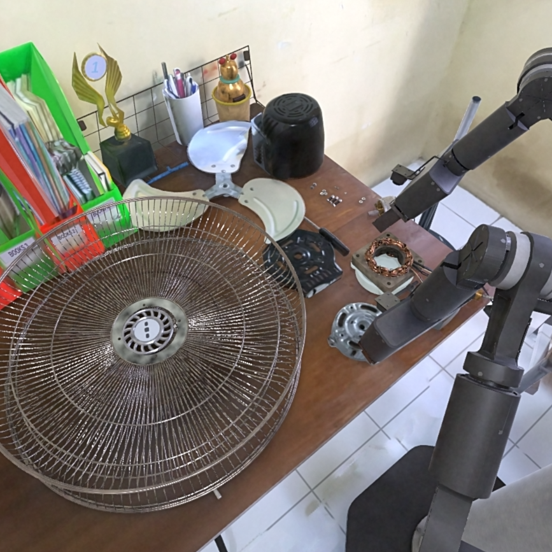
From where the picture was taken, the books at pixel (41, 165) is about 72.2 cm away.
From the viewpoint of this photo, the metal fan guard at pixel (242, 467) is 65.0 cm away.
The direct distance between the books at pixel (41, 165) and the metal fan guard at pixel (242, 467) works out to 57.2 cm.
Of the spot at (218, 163) and the spot at (254, 456), the one in front from the camera's view is the spot at (254, 456).
The 3D distance between the gold black trophy at pixel (117, 157) and the white pen cup at pixel (183, 128) comes to 17.5 cm.
From where the picture was taken, the gold black trophy at pixel (117, 157) is about 95.5 cm away.
In this image, the depth of the spot at (121, 202) is roughly 79.5 cm.
